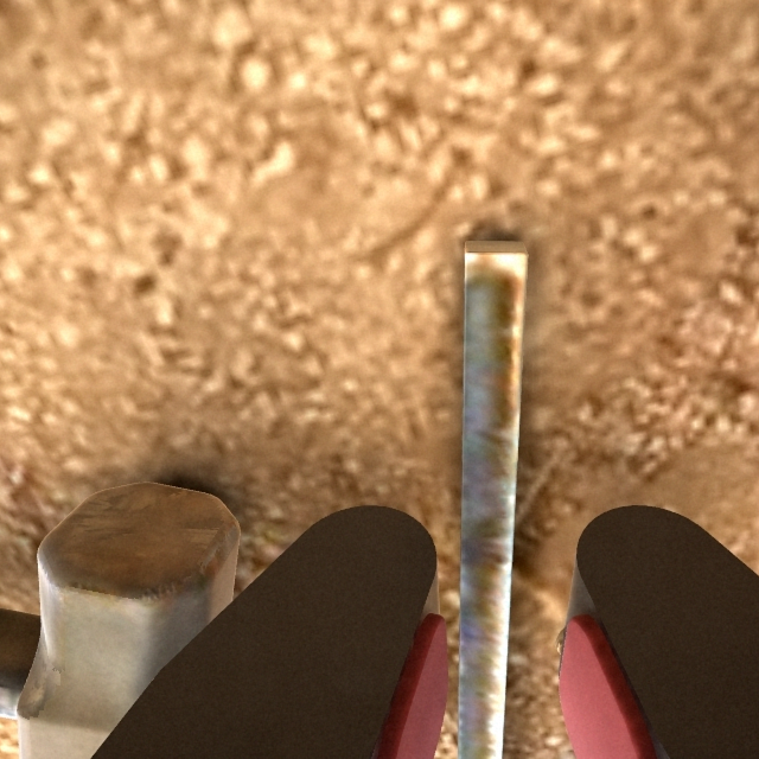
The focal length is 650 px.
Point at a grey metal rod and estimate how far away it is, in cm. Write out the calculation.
Pixel: (493, 455)
Opposite edges: (461, 499), (515, 500)
Apparent size = √((515 − 461)² + (500 − 499)²) = 54 px
True size ≈ 1.1 cm
Depth = focal length × true size / apparent size = 650 × 1.1 / 54 = 13.2 cm
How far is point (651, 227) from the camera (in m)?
0.124
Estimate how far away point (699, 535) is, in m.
0.112
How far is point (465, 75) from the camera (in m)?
0.114
